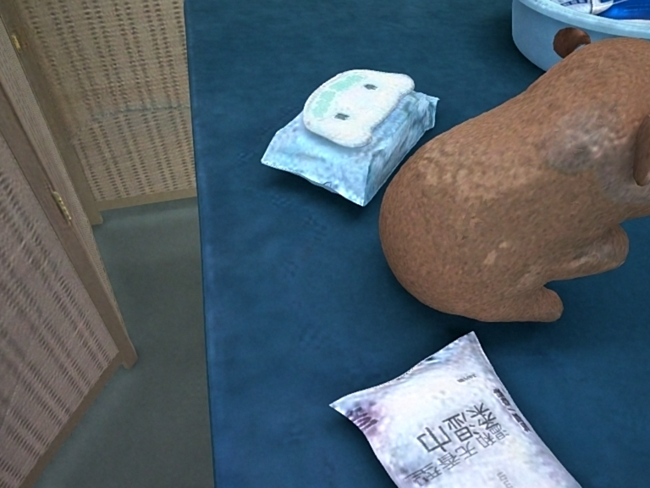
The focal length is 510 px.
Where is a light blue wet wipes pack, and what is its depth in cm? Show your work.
Location: (348, 113)
Edges: (309, 96), (394, 168)
Span in pixels = √((394 − 309)² + (168 − 96)²) = 111 px
Physical span ≈ 10.4 cm
Depth = focal length × physical span / span in pixels = 510 × 10.4 / 111 = 47.8 cm
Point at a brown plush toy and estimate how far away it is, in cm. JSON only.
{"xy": [515, 219], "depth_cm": 28.2}
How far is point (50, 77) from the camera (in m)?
1.156
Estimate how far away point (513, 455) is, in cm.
27.7
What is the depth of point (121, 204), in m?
1.452
